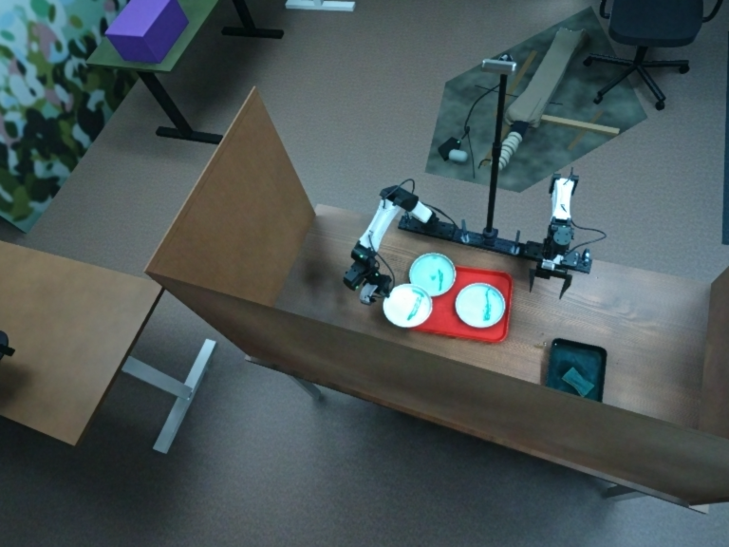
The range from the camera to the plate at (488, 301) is 189 cm.
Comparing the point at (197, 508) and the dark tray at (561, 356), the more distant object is the point at (197, 508).
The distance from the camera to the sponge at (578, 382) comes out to 167 cm.
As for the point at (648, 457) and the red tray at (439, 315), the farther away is the red tray at (439, 315).
